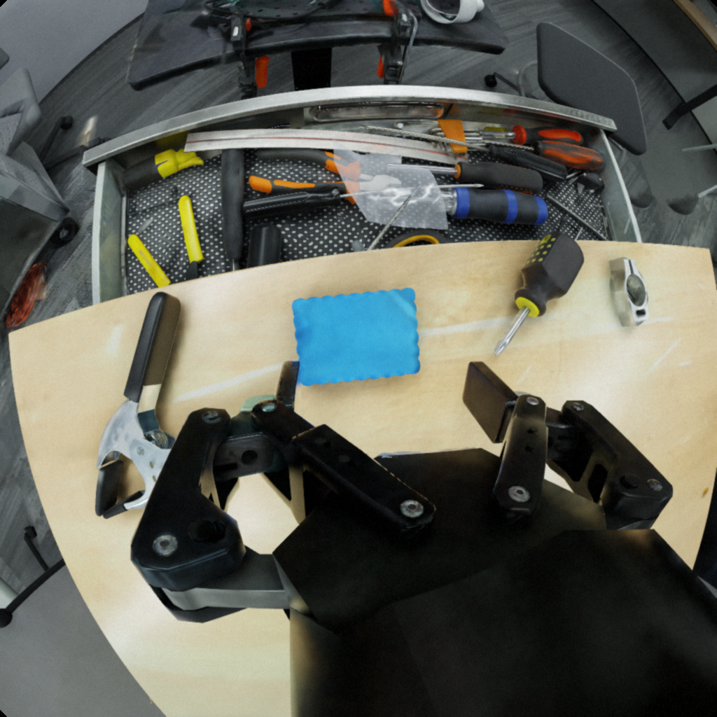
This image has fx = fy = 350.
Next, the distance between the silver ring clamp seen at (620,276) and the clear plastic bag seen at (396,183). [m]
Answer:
That's roughly 0.215 m.
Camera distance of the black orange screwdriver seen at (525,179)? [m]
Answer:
Roughly 0.309 m from the viewpoint.
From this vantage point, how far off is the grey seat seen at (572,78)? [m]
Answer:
The depth is 0.627 m.
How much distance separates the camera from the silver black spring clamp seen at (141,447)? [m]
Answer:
Approximately 0.167 m.
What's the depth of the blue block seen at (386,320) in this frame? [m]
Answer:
The camera is 0.176 m from the blue block seen at (386,320).
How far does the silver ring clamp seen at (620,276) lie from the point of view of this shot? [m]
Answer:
It's roughly 0.209 m from the lens.
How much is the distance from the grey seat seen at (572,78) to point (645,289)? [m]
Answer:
Somewhere around 0.944 m.
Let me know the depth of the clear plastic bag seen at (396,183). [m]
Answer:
It's 0.298 m away.
